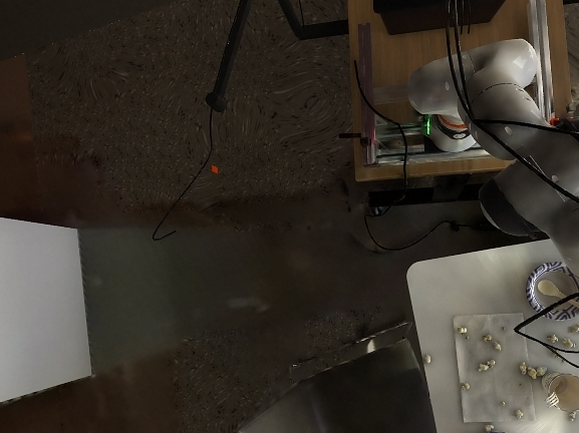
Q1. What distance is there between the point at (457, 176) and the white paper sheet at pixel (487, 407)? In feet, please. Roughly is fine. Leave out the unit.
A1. 2

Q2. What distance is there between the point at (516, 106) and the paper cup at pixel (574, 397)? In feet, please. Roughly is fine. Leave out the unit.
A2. 3

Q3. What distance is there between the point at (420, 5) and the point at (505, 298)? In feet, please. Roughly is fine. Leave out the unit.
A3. 3

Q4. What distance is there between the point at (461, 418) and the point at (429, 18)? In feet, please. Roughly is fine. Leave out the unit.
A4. 4

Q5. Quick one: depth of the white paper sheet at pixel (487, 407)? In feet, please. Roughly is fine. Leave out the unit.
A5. 4

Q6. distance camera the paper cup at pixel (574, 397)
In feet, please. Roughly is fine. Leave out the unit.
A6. 4

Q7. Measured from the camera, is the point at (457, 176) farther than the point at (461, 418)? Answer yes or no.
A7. Yes.

